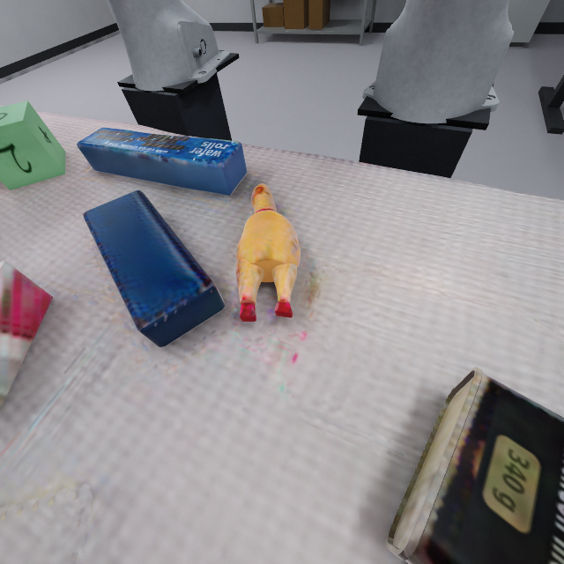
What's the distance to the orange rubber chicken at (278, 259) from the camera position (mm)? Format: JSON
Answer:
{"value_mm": 209}
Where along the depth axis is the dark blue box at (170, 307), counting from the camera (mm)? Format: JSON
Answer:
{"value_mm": 188}
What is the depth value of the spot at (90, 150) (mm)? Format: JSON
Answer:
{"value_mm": 337}
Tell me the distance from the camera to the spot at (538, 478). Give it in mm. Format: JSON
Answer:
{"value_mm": 107}
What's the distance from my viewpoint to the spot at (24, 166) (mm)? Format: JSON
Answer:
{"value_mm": 349}
